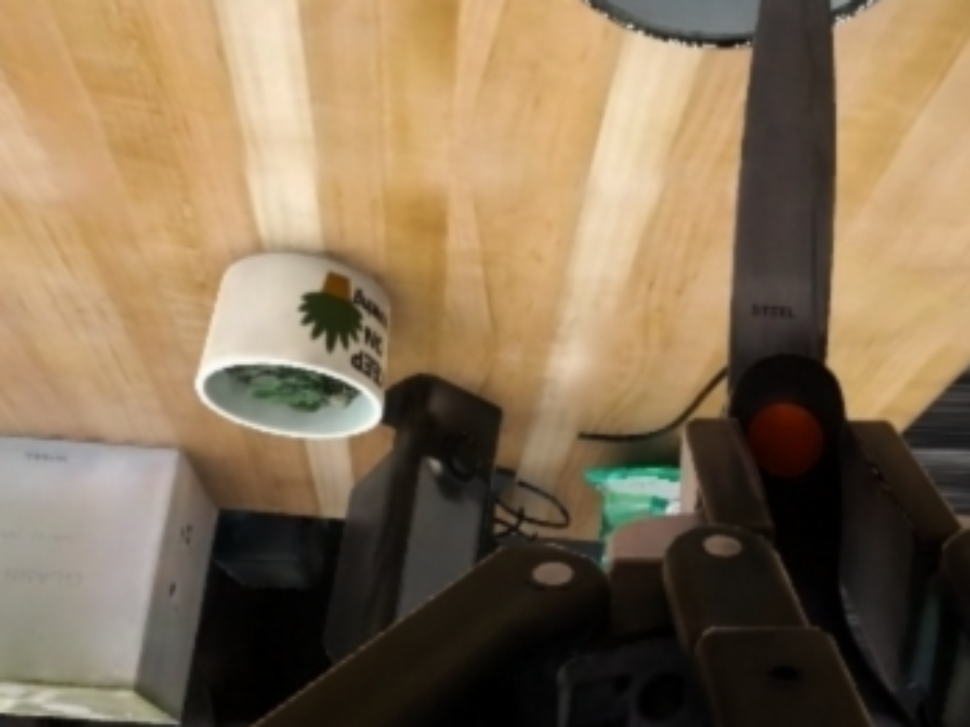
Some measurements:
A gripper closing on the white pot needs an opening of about 76 millimeters.
